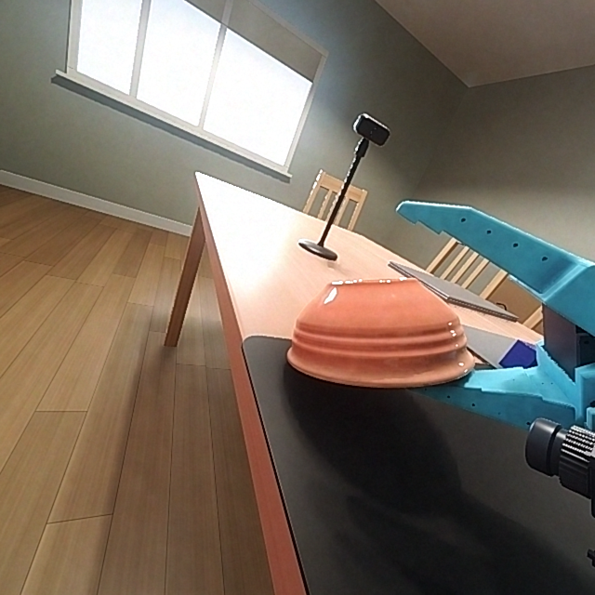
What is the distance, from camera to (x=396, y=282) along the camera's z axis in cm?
13.9

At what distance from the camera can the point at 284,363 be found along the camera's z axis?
0.552 feet

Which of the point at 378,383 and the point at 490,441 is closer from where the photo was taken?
the point at 378,383

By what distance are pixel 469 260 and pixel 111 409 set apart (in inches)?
63.73

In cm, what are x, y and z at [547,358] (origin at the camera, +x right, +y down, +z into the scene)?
(11.0, 2.7, 12.1)

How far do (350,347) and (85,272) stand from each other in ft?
6.030

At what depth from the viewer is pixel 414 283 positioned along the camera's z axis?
0.471 feet

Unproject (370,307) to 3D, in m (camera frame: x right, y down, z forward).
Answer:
(0.034, 0.005, 0.129)

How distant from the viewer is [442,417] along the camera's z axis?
0.599ft

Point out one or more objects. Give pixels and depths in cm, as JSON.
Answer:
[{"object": "orange bowl", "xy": [396, 338], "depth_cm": 11.9}, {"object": "laptop", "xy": [456, 298], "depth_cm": 60.1}]

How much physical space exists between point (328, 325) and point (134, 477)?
2.960 ft

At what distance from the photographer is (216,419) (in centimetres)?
100.4

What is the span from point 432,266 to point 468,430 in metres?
1.501

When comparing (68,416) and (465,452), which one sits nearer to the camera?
(465,452)

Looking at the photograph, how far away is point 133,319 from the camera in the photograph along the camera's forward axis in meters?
1.322

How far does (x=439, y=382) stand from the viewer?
117mm

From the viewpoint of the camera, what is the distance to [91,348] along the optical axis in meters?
1.075

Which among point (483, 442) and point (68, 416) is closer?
point (483, 442)
